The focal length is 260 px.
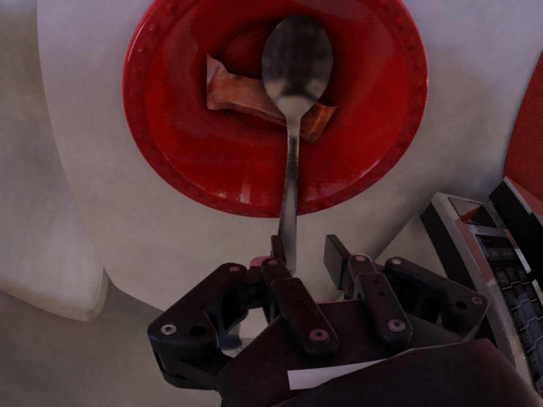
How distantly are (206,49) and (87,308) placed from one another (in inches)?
14.90

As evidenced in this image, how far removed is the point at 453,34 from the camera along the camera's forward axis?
0.390 feet

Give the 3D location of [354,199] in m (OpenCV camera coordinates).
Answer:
(0.075, -0.004, 0.228)

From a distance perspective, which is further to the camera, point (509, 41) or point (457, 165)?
point (457, 165)

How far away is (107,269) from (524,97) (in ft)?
1.673

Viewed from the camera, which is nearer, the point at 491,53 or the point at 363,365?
the point at 363,365

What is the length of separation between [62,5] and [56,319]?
61.5cm

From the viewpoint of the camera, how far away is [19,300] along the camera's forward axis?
1.292 ft

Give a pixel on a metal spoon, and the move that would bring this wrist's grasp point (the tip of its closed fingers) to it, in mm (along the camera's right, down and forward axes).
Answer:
(290, 55), offset (-11, -107, -51)

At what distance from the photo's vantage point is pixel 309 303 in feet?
0.277

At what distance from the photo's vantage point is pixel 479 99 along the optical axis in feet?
0.499

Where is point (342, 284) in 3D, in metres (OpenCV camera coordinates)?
(0.039, 0.045, 0.136)

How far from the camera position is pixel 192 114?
0.139 metres

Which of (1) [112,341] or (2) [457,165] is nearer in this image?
(2) [457,165]

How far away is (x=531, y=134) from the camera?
0.168m

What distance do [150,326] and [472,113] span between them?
0.250m

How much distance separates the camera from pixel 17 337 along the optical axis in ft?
1.100

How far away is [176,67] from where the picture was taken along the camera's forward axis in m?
0.108
